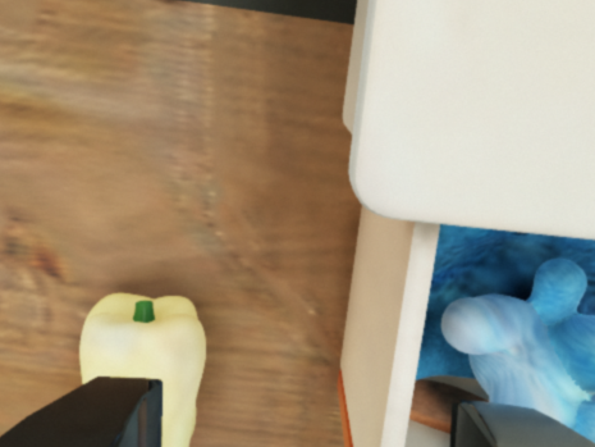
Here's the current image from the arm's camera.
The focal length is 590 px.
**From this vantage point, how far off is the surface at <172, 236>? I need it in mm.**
222

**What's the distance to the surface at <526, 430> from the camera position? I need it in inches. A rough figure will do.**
3

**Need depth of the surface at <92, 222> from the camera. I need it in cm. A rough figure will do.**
22

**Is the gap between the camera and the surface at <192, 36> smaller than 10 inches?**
yes

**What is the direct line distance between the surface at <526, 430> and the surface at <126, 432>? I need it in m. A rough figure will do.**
0.06

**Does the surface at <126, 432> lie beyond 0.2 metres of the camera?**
no

